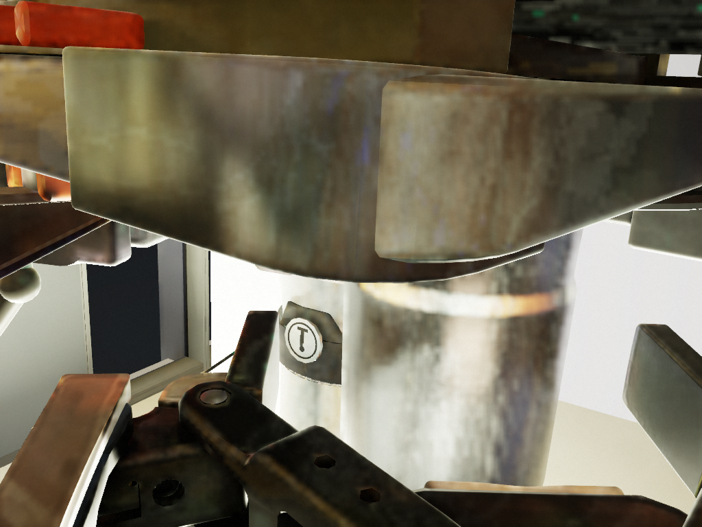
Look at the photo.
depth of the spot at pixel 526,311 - 13.5 cm
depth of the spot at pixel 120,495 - 10.7 cm
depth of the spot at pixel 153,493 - 11.0 cm
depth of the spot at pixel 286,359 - 50.1 cm
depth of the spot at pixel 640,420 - 15.3 cm
